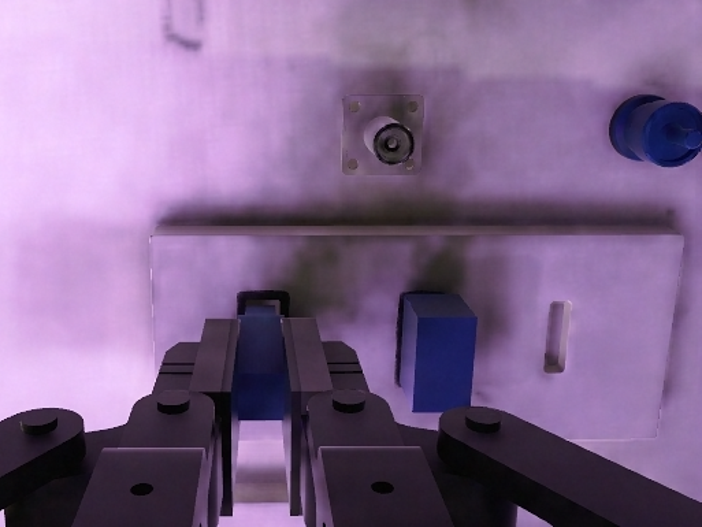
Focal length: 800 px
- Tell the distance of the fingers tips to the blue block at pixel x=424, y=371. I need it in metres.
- 0.035 metres.
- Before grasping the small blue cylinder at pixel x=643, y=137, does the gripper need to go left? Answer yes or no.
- no
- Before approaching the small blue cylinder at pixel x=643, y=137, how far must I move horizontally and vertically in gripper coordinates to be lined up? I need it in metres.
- Shift 0.077 metres right and 0.045 metres up.
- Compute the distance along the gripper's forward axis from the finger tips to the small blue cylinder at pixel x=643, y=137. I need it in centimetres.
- Looks like 1.7 centimetres.
